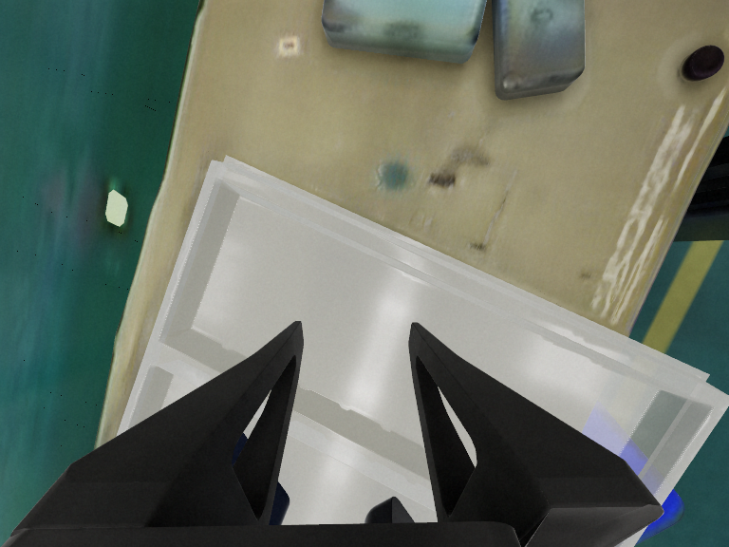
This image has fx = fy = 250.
**does the spot at (173, 77) sit closer to the lens than the small black round cap near (700, 62) does
(yes/no)**
no

**The spot at (455, 60) and the spot at (81, 248): which one is nearer to the camera?**
the spot at (455, 60)

**Say which is nearer to the lens: the spot at (268, 503) or the spot at (69, 480).**
the spot at (69, 480)

